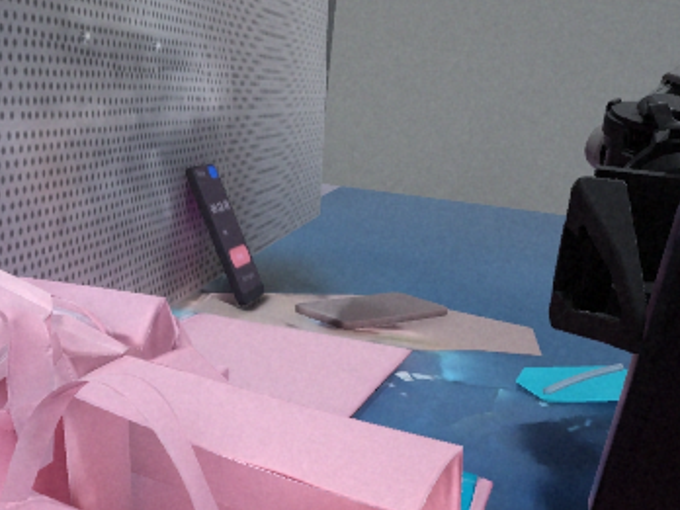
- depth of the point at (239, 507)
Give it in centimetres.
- 45.2 cm
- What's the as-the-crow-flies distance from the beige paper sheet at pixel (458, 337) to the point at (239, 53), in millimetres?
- 438 mm
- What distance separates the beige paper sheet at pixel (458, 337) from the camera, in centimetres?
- 97.4 cm
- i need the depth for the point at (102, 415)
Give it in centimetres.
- 43.7 cm
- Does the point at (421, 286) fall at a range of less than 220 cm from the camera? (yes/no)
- Yes
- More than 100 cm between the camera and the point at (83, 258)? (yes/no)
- No
